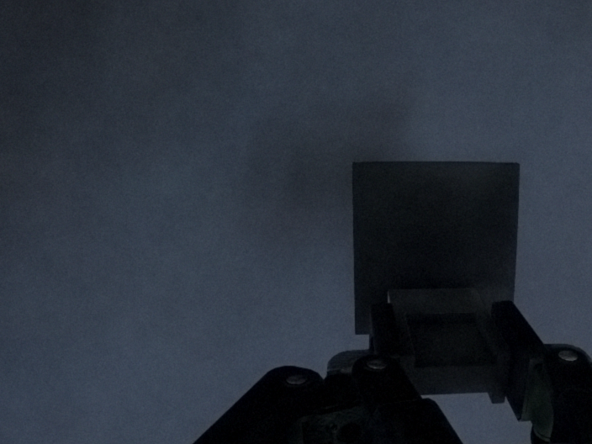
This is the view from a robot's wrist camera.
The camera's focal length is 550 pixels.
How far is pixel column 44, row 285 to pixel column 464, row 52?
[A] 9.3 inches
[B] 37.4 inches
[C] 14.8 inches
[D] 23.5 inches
[A]

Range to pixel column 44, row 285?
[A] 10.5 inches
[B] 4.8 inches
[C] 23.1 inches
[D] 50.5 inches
[A]

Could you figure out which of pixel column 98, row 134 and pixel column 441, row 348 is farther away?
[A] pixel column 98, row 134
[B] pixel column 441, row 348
[A]

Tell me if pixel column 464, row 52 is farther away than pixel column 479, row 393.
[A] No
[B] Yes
[A]

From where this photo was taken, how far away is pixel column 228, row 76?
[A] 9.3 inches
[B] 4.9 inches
[A]

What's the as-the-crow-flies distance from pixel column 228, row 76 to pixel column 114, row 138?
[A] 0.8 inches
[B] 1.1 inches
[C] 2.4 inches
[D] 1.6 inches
[C]

